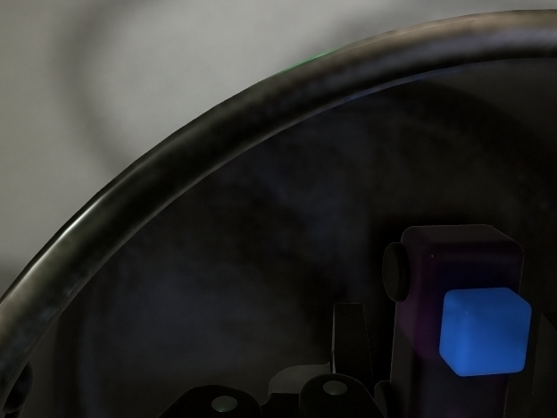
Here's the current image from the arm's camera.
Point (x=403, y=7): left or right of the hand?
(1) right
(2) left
(2) left
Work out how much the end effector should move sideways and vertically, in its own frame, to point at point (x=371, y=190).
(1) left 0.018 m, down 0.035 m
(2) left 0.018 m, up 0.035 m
(2) left 0.018 m, up 0.035 m
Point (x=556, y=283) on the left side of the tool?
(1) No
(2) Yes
(1) No
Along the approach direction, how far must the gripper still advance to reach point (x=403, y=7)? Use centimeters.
1.4 cm
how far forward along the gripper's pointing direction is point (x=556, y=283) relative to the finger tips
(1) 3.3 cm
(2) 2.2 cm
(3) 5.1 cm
(2) 2.2 cm
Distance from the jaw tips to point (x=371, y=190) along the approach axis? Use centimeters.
0.9 cm
